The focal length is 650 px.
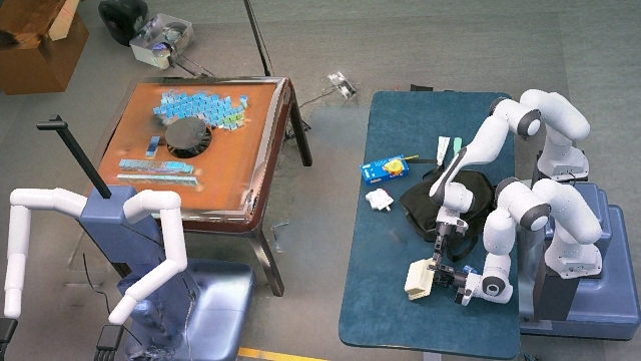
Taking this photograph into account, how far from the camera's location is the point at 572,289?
276.0 centimetres

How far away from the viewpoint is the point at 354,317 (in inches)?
105.93

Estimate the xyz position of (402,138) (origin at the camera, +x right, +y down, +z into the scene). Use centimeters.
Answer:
(40.9, -20.8, 324.2)

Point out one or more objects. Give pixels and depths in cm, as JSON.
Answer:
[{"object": "blue cookie box", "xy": [371, 170], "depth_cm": 308.1}, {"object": "yellow tape measure", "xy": [397, 165], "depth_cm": 303.4}, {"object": "beige food container", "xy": [418, 289], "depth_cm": 262.1}]

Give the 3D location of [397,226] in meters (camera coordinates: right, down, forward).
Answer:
(0.348, 0.207, 2.932)

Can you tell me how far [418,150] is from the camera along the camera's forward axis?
3180mm

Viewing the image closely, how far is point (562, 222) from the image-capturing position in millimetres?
2365

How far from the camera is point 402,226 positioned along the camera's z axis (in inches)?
115.29

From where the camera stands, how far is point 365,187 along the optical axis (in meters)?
3.093

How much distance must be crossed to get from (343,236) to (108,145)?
1.422 m

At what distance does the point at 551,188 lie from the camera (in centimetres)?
222.9

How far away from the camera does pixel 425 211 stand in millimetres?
2927

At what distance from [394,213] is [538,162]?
715mm

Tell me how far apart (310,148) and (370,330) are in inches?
72.91

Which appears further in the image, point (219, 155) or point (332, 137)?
point (332, 137)

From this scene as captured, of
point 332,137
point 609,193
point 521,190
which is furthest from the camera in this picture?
point 332,137

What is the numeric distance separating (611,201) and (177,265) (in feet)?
8.270

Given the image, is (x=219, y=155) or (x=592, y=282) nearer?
(x=592, y=282)
